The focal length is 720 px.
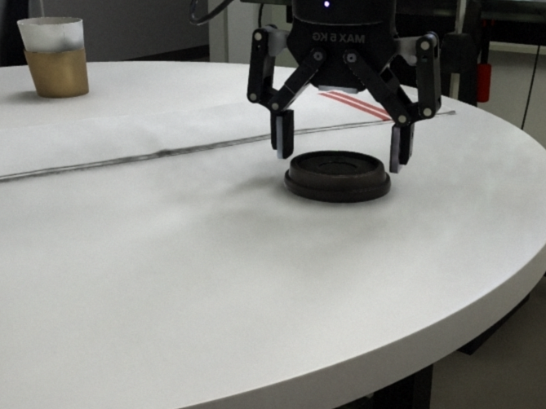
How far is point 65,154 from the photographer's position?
0.623m

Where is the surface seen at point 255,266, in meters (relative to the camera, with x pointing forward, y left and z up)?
(0.430, 0.010, -0.037)

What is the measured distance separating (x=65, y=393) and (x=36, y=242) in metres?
0.175

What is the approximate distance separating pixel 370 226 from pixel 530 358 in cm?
134.6

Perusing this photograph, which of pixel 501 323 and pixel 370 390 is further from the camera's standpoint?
pixel 501 323

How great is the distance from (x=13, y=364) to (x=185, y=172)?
11.41 inches

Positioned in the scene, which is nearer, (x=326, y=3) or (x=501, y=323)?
(x=326, y=3)

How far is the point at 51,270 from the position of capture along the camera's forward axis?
42.4 centimetres

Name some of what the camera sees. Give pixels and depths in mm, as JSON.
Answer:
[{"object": "coffee cup", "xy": [61, 39], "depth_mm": 842}, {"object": "white towel", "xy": [106, 149], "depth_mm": 635}]

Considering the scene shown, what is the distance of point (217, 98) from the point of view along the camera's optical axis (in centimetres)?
86.9

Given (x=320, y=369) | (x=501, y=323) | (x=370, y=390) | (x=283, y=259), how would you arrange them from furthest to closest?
(x=501, y=323) > (x=283, y=259) > (x=370, y=390) > (x=320, y=369)

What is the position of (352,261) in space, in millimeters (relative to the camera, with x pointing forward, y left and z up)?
(435, -48, -35)

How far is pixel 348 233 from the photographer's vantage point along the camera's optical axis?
476 millimetres

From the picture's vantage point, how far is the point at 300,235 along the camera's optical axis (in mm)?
474

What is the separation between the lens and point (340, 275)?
417 mm

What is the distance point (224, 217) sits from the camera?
503mm

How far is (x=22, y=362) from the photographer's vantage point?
0.333 meters

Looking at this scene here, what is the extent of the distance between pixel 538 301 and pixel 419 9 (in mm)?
1207
